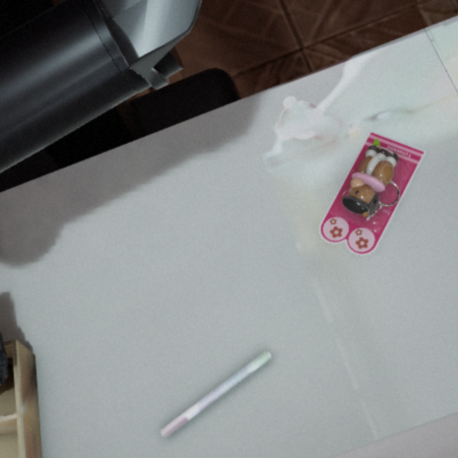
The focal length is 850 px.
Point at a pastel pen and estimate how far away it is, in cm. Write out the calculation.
Location: (223, 389)
Opposite edges: (161, 435), (269, 353)
Size in the image = sqrt((269 - 161)**2 + (435 - 353)**2) = 136 px
Actual size ~ 12.6 cm
Distance = focal length * actual size / size in the image = 850 * 12.6 / 136 = 78.8 cm
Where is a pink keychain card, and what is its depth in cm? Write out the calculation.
Location: (362, 209)
Opposite edges: (343, 179), (397, 207)
Size in the image = sqrt((397 - 343)**2 + (207 - 179)**2) = 61 px
Actual size ~ 6.2 cm
Distance = focal length * actual size / size in the image = 850 * 6.2 / 61 = 86.4 cm
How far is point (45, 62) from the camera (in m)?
0.536
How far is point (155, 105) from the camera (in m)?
1.858
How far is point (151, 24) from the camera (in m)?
0.491
